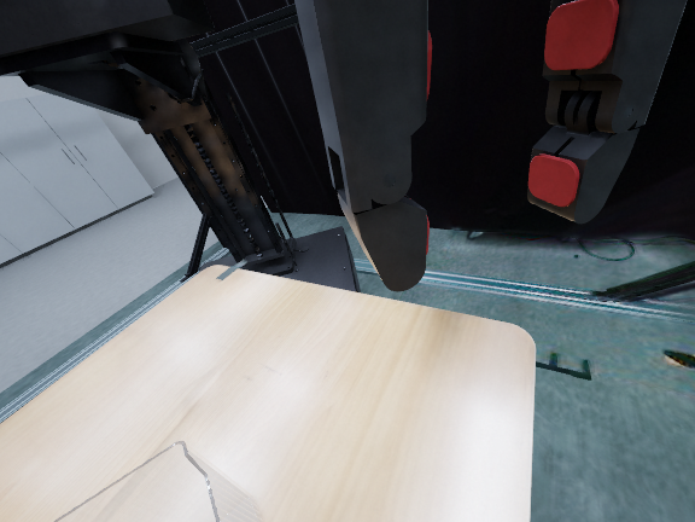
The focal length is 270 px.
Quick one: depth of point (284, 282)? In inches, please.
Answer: 19.1
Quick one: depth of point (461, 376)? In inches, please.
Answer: 10.7
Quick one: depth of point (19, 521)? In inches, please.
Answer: 11.5
